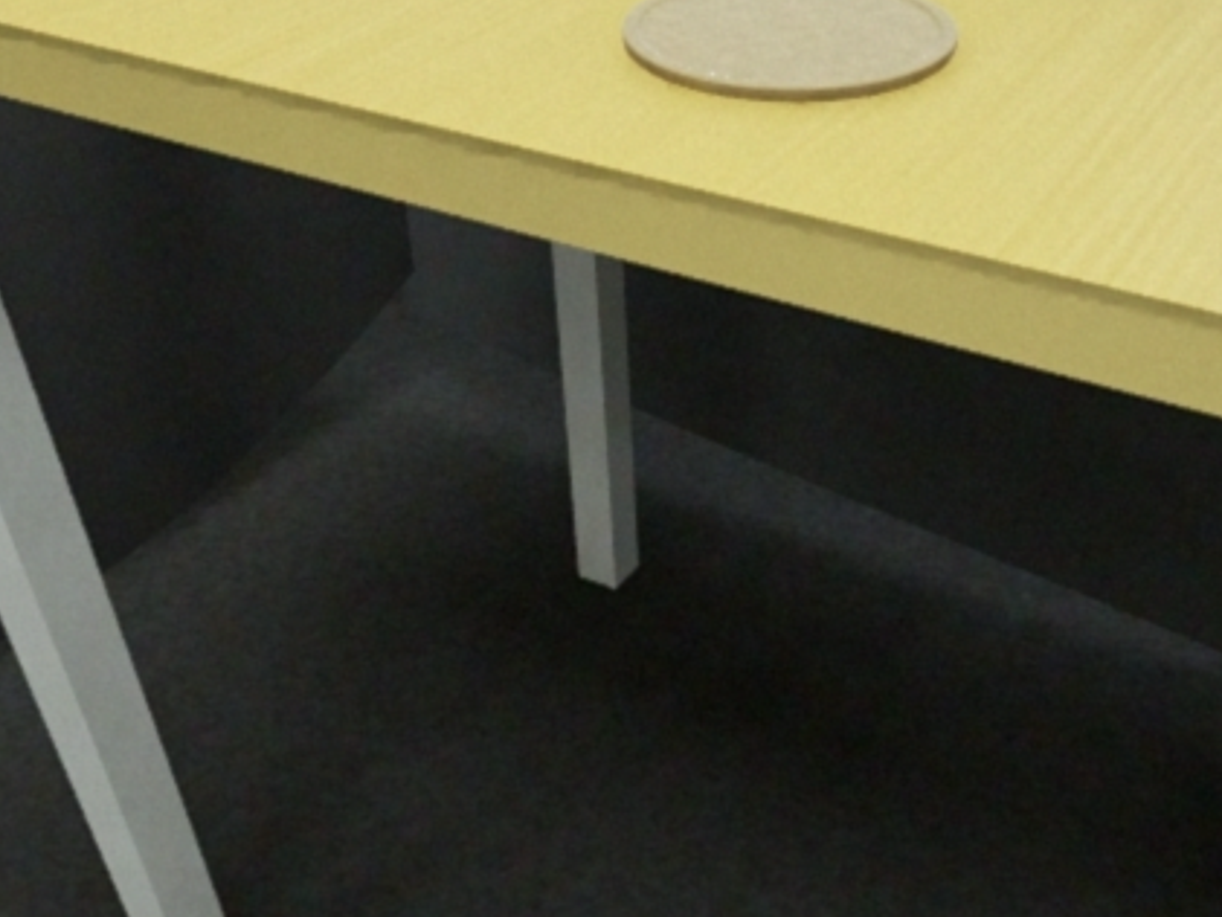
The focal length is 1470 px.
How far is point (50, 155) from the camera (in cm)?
118.4
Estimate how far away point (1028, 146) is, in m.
0.351
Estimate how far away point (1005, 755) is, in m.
1.216
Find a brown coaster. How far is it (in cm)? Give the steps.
Pixel: (747, 44)
Edge pixels: (621, 36), (957, 36)
Size in pixels = 957 − 621 = 336 px
Actual size ≈ 9.0 cm
Depth = focal length × actual size / size in pixels = 1470 × 9.0 / 336 = 39.4 cm
